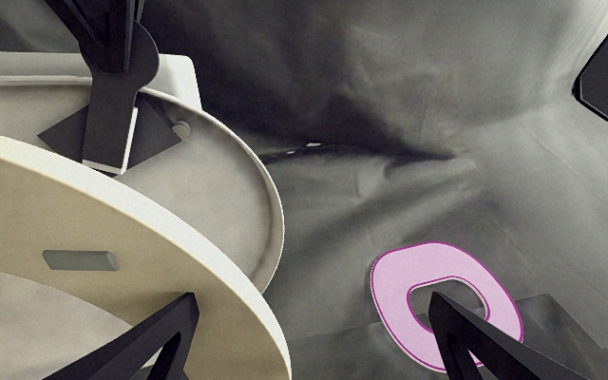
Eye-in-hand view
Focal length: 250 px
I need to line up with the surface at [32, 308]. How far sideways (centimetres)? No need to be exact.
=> left: 29 cm
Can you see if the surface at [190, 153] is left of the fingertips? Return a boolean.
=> true
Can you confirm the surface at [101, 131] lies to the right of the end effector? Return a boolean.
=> false
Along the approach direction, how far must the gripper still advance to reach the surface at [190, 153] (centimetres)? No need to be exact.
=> approximately 16 cm
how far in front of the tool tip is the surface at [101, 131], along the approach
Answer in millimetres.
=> approximately 99 mm
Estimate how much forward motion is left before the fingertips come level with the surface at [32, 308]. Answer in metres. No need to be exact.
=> approximately 0.10 m
